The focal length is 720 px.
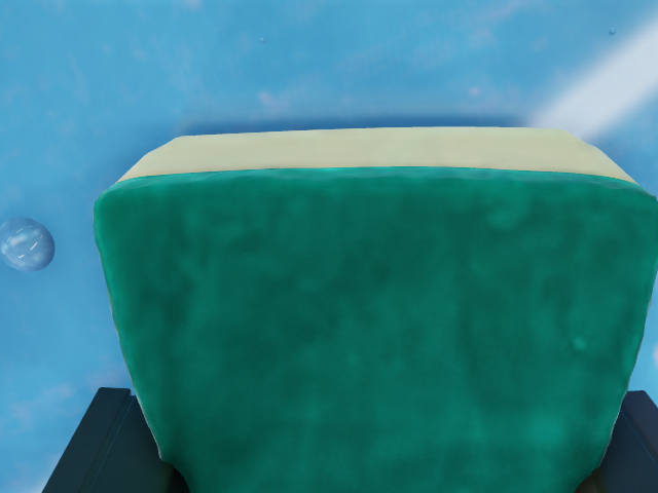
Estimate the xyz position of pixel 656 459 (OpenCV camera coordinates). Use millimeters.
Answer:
(45, 29, 98)

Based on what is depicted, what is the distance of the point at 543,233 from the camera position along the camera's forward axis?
8.2 centimetres

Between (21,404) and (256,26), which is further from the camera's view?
(21,404)

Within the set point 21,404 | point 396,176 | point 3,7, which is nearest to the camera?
point 396,176

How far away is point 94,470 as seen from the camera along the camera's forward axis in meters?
0.096

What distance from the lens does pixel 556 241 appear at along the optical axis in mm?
83

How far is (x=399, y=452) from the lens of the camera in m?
0.096

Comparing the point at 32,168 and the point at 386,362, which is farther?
the point at 32,168

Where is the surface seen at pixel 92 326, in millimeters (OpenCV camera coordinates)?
(-42, 14, 127)

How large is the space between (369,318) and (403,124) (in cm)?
4.0

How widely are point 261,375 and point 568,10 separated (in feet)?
0.232

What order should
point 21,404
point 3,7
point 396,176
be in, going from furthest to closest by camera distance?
point 21,404
point 3,7
point 396,176

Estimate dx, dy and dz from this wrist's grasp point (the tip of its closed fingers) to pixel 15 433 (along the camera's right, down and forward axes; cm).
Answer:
(-6.6, 0.5, 1.1)

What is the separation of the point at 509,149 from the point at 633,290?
0.078 feet

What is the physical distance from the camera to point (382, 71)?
0.112 meters

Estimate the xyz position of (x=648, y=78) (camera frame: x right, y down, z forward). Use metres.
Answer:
(0.050, -0.026, 0.112)

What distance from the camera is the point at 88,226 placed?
0.121 meters

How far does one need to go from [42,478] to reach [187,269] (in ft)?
0.256

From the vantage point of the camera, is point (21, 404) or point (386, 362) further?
point (21, 404)

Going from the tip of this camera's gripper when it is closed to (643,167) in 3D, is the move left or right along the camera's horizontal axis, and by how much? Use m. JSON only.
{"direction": "right", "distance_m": 0.044}

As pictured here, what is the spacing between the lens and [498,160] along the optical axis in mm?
89

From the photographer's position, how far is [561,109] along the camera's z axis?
11.4 centimetres

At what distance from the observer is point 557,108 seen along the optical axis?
11.4cm

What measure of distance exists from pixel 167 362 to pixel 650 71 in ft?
0.278

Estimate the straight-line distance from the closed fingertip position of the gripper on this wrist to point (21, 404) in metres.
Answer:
0.065
